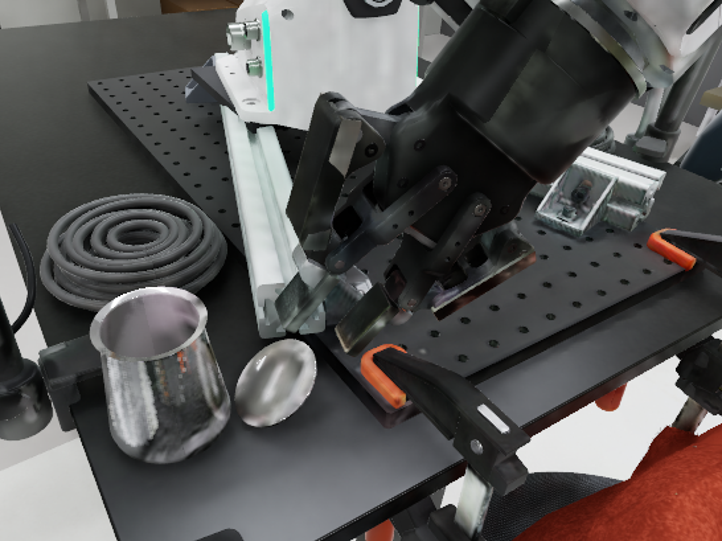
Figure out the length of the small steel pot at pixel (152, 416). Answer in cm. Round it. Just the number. 9
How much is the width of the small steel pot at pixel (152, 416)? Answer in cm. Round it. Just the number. 5
